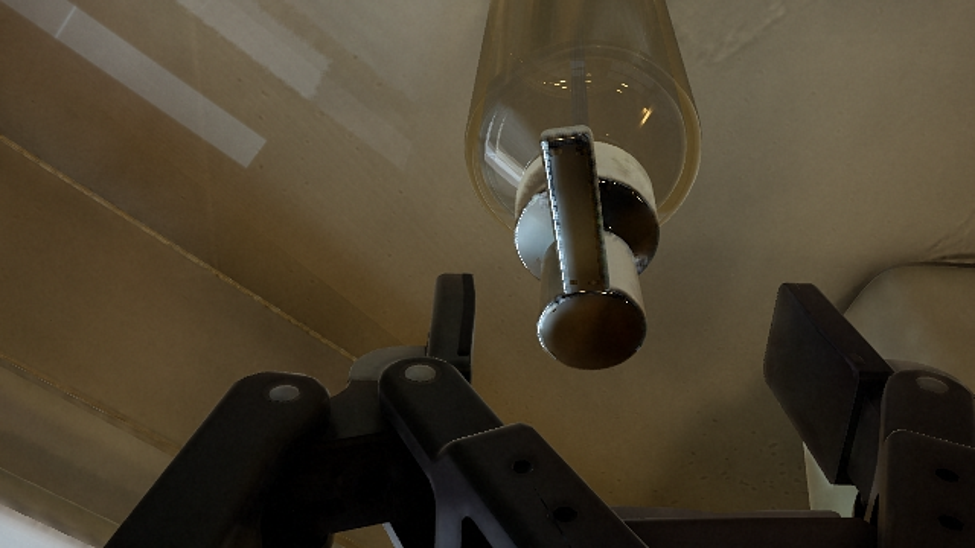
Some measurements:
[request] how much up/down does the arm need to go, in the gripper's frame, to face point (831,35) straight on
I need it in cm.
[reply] up: 2.9 cm
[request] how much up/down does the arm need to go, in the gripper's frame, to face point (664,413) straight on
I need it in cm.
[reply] down: 18.2 cm
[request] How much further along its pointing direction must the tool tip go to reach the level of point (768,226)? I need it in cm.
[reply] 20.9 cm
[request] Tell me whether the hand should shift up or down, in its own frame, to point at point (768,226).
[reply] down
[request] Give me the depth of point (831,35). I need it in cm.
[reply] 33.2 cm
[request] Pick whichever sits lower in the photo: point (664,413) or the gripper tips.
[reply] point (664,413)
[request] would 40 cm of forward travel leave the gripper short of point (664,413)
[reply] nope
